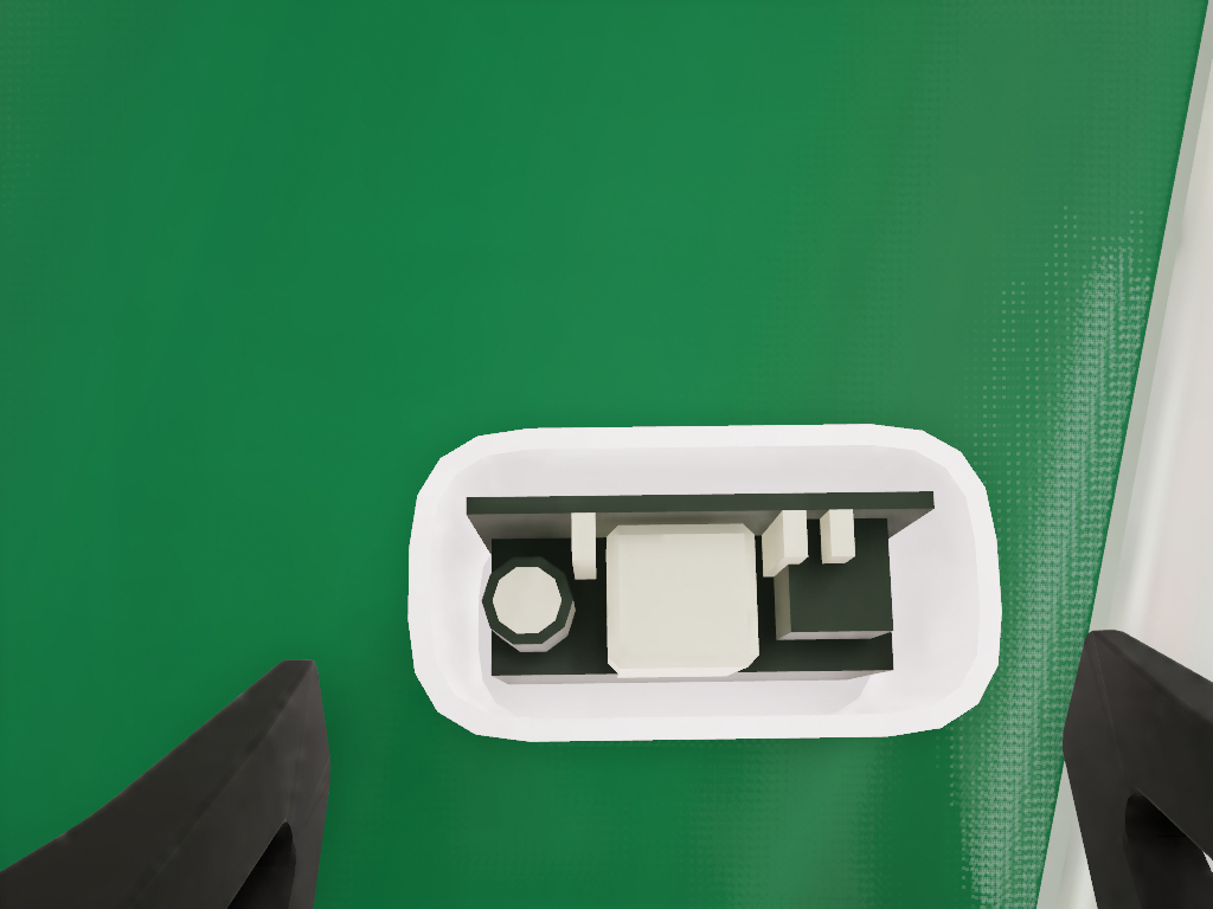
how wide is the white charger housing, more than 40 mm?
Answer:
No.
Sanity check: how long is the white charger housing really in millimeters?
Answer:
49
